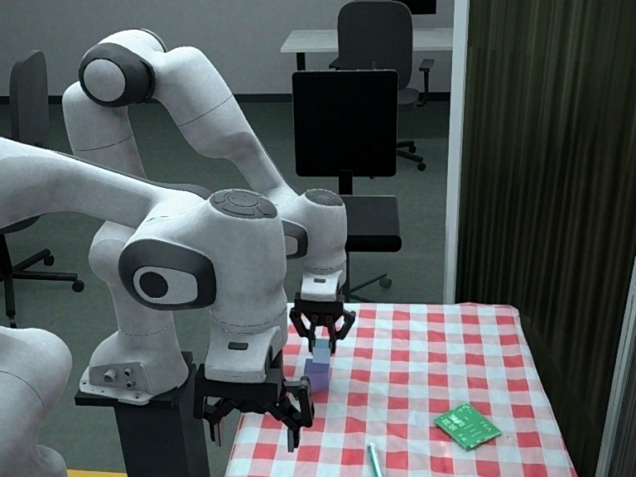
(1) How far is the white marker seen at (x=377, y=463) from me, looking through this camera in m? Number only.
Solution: 1.23
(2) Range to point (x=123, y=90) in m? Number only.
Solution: 1.10
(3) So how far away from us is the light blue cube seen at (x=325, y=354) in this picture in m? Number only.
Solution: 1.40
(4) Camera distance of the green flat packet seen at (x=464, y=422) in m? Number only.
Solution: 1.32
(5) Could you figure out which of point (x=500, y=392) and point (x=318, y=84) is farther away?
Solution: point (x=318, y=84)
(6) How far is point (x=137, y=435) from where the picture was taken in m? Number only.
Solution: 1.47
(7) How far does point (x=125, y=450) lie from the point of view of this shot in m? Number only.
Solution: 1.49
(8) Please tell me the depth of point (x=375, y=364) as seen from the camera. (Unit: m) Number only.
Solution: 1.51
